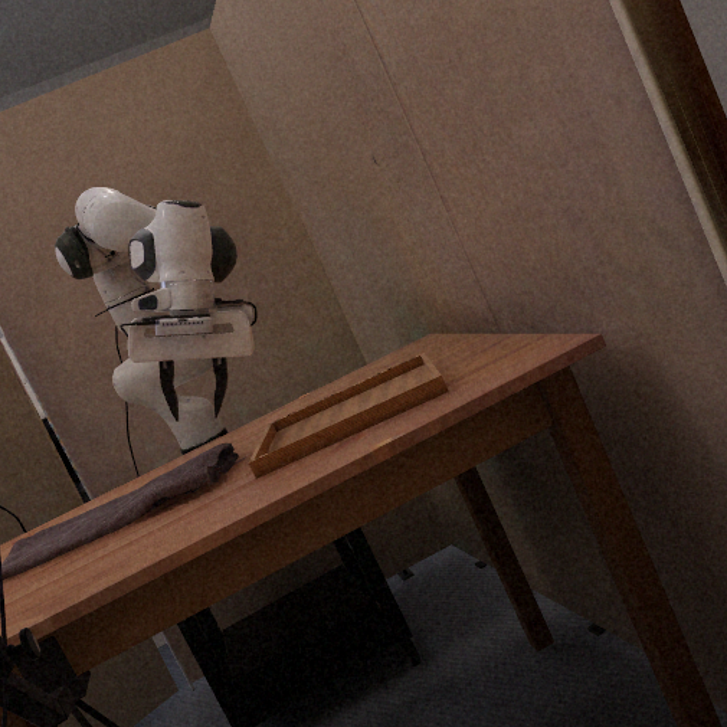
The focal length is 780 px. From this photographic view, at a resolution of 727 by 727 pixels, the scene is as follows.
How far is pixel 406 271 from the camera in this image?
68.01 inches

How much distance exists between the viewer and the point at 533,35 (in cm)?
89.8

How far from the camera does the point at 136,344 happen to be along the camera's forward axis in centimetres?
125.1

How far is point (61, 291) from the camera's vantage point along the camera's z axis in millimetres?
2166

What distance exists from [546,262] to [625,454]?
31.6cm

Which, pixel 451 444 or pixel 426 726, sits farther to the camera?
pixel 426 726

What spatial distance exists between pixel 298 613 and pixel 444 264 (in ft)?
3.349

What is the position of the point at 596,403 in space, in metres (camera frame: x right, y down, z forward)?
(0.358, 0.062, 1.194)

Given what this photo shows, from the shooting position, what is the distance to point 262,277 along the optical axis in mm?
2279

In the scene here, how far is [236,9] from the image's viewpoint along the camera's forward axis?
1.952m

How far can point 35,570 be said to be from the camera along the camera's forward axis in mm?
1134

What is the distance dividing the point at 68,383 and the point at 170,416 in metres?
0.547

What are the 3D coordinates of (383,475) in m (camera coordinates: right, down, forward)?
(0.025, 0.140, 0.966)

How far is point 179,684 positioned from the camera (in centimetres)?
238.5

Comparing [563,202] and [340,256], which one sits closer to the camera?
[563,202]

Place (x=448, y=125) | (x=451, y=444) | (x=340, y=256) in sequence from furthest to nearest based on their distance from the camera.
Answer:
(x=340, y=256) → (x=448, y=125) → (x=451, y=444)

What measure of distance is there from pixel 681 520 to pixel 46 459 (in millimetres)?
1702
